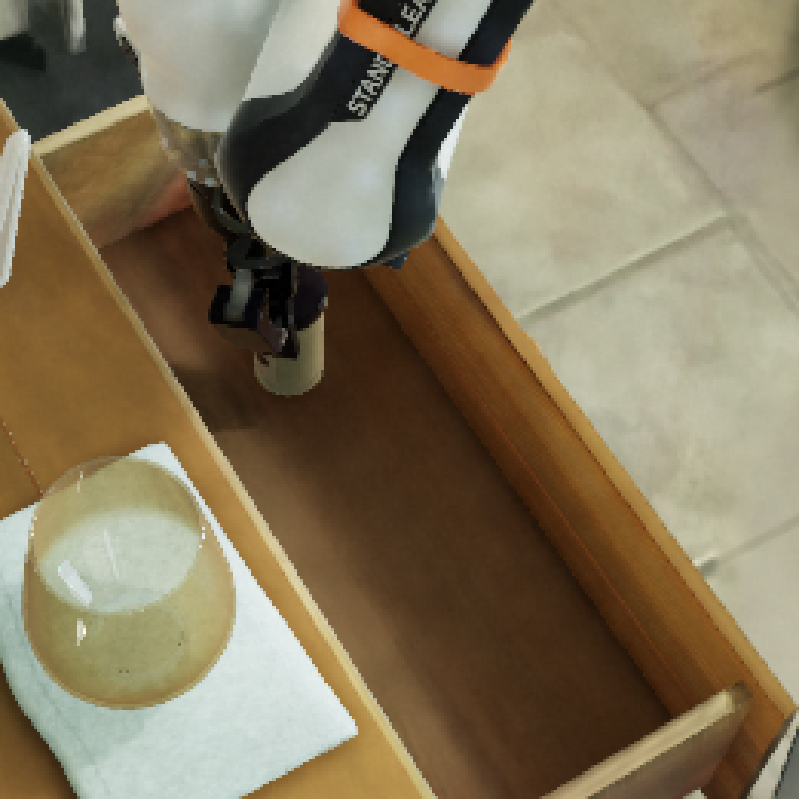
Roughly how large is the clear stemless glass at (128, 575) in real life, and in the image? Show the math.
Actual size ≈ 10.5 cm
Opposite edges: (128, 456), (128, 709)
Size in pixels = 709 - 456 = 253 px
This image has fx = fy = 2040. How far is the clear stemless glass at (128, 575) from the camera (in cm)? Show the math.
Depth = focal length * actual size / size in pixels = 2040 * 10.5 / 253 = 84.7 cm
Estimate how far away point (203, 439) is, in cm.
96.0
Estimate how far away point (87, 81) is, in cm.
215.2
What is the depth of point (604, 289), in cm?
203.8
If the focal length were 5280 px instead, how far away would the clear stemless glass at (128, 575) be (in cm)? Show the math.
Depth = focal length * actual size / size in pixels = 5280 * 10.5 / 253 = 219.1 cm
